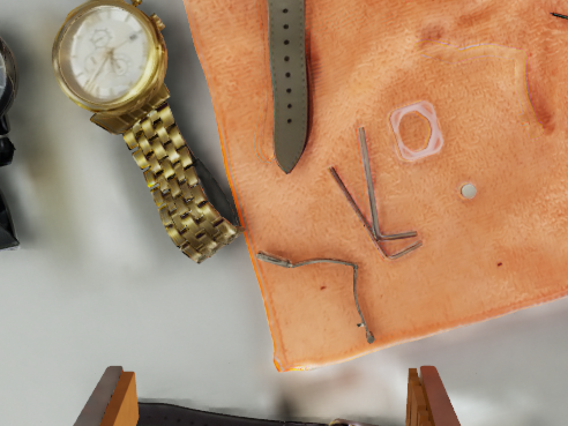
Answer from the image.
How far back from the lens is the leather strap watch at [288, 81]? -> 32.5 cm
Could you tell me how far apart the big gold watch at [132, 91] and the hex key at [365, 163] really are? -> 10.2 cm
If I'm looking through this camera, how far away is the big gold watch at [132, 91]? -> 30.8 cm
